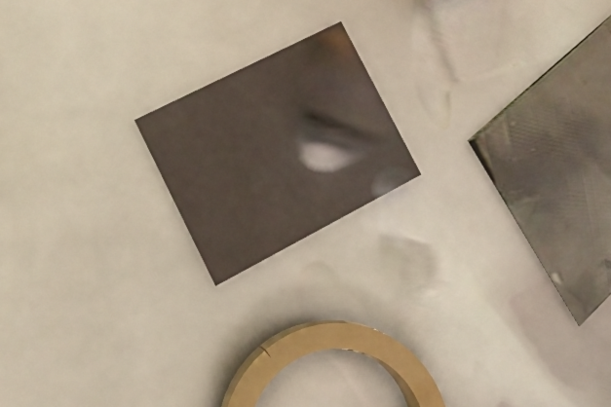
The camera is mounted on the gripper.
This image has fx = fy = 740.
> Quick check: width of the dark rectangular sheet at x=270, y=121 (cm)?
10.8cm
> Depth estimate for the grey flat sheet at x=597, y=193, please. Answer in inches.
14.1in
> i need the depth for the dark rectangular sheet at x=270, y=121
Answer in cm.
34.1cm
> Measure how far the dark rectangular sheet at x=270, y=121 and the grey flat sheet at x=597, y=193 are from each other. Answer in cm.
16.3cm
